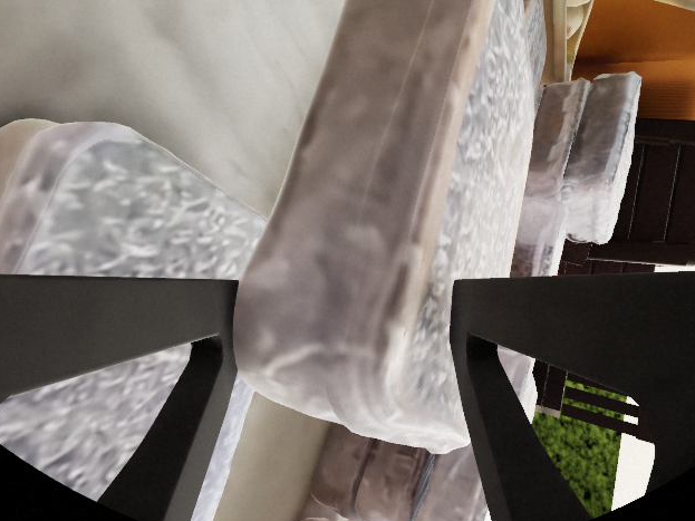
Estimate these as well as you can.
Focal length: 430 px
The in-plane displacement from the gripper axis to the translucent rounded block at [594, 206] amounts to 20.6 centimeters to the right and 3.5 centimeters down.
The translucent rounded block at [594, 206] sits 35.8 centimeters from the gripper's fingertips.
